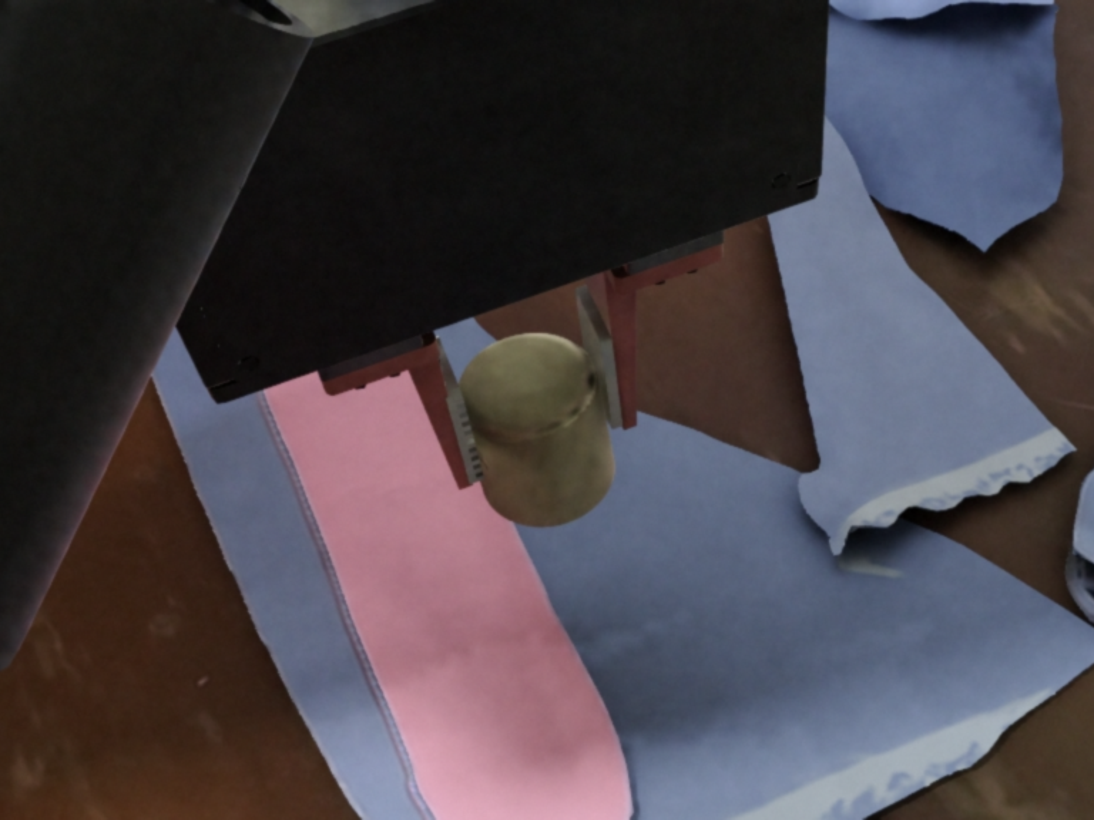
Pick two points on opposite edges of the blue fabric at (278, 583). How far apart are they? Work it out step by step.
Actual span ~ 2.8 cm
Opposite edges: (243, 598), (331, 562)
Apparent span = sqrt((331 - 243)**2 + (598 - 562)**2) = 95 px
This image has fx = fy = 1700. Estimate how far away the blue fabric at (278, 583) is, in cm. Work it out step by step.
Distance = focal length * actual span / apparent span = 1700 * 2.8 / 95 = 50.1 cm
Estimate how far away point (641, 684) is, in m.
0.494
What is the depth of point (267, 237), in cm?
32.2
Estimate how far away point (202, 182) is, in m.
0.196
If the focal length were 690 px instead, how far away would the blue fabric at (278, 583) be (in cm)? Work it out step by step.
Distance = focal length * actual span / apparent span = 690 * 2.8 / 95 = 20.3 cm
